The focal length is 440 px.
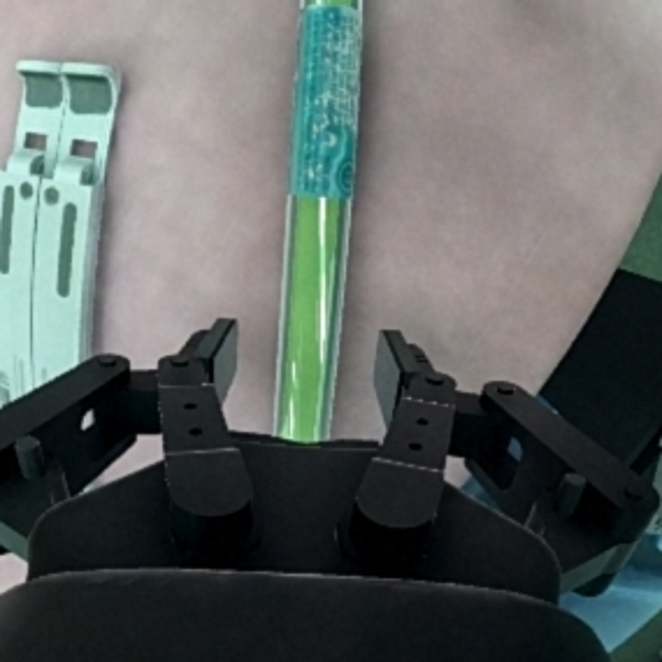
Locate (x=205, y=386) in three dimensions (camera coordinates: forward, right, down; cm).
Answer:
(9.2, -2.6, 1.3)

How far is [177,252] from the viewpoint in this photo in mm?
194

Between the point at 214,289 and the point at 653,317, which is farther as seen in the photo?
the point at 653,317

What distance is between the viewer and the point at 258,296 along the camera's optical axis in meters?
0.203

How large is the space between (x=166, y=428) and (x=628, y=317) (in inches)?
14.78

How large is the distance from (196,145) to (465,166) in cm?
12.5

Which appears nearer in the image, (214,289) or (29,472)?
(29,472)

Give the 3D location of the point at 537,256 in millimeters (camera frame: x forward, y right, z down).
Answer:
(203, 105, -33)

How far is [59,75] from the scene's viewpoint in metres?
0.151

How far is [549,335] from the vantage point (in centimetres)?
21.8

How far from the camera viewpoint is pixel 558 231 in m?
0.199

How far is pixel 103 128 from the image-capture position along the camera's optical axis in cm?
16.8

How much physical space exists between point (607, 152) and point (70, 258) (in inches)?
10.79

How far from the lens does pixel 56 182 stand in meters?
0.164

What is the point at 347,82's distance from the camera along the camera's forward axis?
0.147 meters

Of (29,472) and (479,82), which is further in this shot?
(479,82)

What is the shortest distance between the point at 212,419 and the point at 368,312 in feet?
0.444
